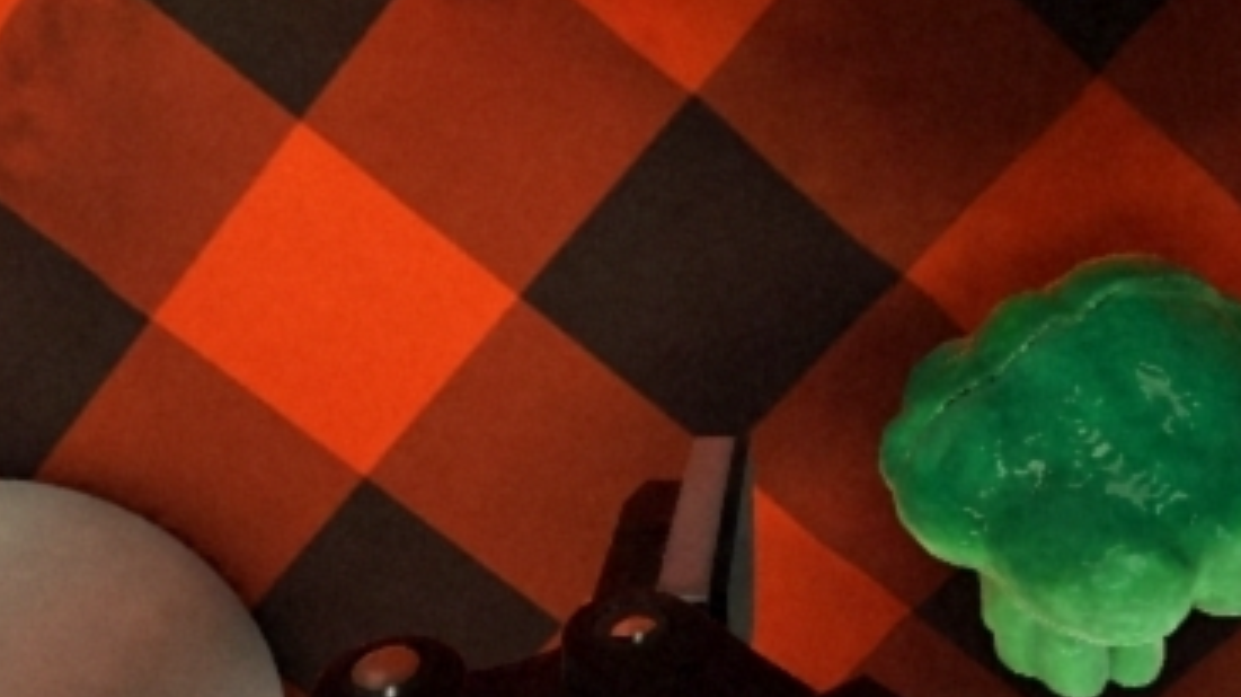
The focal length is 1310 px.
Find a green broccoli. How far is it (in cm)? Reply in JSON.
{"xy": [1124, 377], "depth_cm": 15.3}
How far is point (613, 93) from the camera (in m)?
0.19
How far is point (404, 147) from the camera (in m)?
0.19
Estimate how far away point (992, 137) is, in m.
0.19
